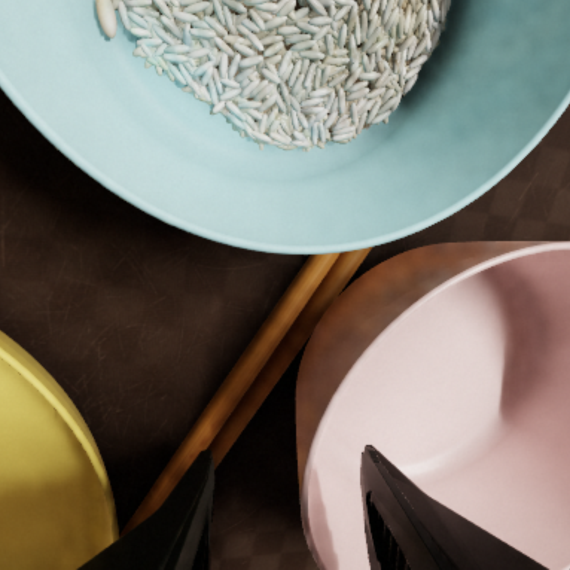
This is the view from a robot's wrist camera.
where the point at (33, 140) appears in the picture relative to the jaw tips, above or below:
Above.
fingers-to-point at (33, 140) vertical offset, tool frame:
Up by 3.5 in.
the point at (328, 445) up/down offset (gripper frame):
Down by 0.7 in.
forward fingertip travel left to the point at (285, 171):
0.9 in.
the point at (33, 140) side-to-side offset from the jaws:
Left by 2.6 in.
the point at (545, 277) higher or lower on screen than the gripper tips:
Higher.
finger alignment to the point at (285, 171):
Left by 0.1 in and up by 3.2 in.
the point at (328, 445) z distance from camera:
5.9 in.
